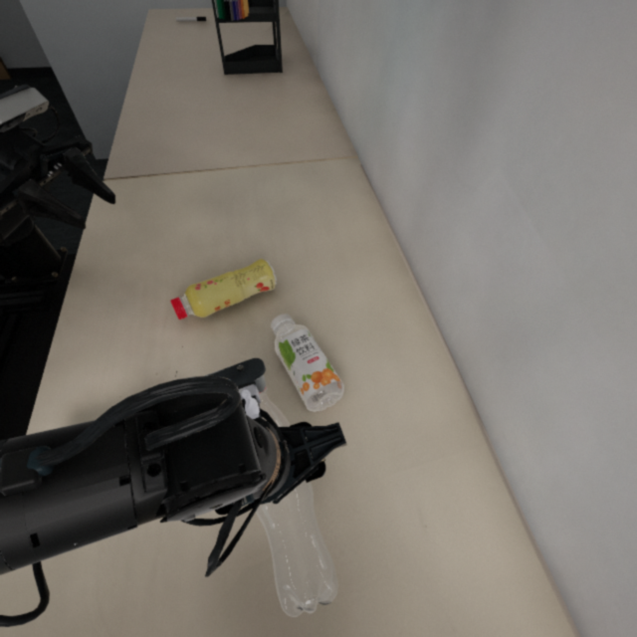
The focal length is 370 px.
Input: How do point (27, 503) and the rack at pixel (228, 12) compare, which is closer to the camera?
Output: Pretty sure it's point (27, 503).
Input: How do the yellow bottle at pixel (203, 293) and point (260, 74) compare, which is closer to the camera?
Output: Pretty sure it's the yellow bottle at pixel (203, 293).
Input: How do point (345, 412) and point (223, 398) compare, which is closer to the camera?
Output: Pretty sure it's point (223, 398).
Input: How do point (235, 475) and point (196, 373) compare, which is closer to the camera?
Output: Pretty sure it's point (235, 475).
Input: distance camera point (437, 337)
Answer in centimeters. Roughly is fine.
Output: Close to 68cm.
